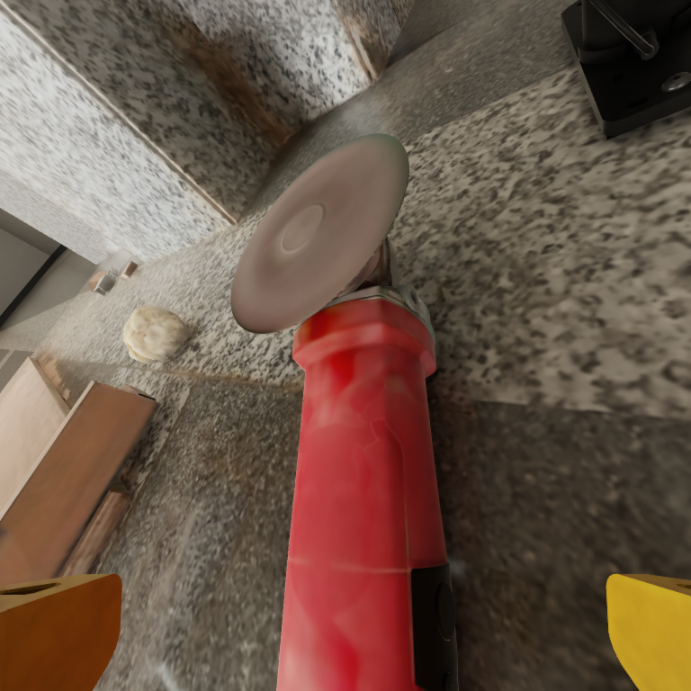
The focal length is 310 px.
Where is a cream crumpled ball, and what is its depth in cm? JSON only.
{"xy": [154, 342], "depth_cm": 42.9}
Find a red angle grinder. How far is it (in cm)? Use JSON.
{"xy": [352, 345], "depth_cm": 15.5}
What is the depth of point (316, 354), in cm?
16.7
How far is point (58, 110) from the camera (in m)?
0.475
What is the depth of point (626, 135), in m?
0.206
